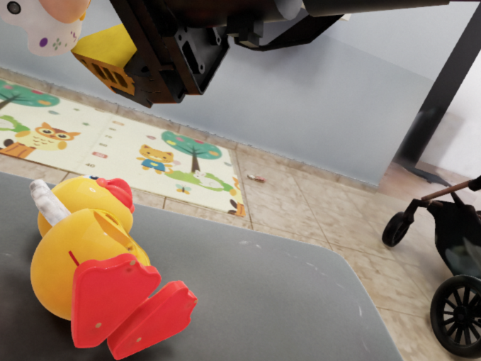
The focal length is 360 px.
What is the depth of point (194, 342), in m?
0.321
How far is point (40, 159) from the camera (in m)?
1.317
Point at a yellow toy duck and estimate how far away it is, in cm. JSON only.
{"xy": [98, 271], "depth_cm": 21.6}
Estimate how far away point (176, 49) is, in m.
0.158
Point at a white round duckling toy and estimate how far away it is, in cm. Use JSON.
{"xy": [50, 14], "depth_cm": 18.6}
